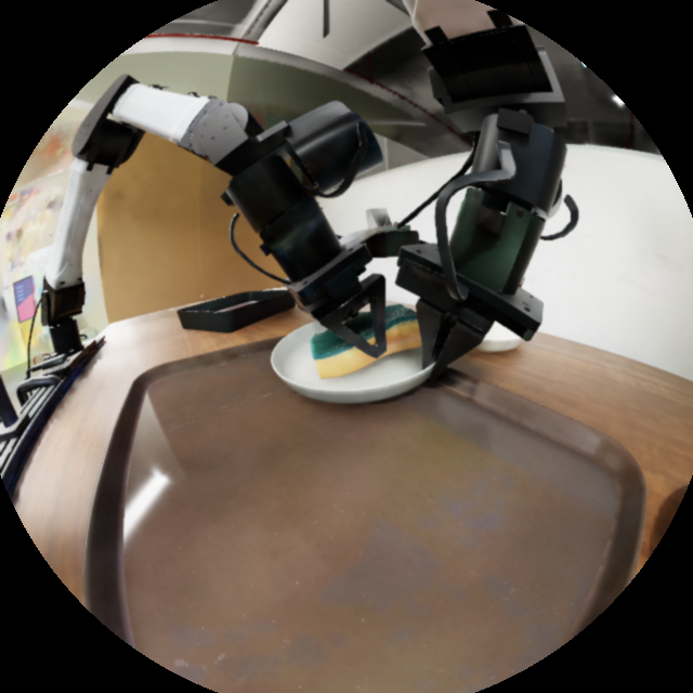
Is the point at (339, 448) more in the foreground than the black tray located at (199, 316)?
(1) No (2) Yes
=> 2
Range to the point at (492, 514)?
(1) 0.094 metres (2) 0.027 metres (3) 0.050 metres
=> 1
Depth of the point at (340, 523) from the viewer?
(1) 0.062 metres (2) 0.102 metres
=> 2
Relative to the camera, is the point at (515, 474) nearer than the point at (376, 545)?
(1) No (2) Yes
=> 1
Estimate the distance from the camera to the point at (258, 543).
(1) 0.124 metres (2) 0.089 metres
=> 2
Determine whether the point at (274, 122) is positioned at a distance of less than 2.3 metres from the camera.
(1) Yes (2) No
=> 1
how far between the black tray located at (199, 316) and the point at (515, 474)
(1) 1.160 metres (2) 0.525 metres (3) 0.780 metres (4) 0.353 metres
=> 2
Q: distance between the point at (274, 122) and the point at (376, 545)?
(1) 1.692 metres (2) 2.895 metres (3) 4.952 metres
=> 1
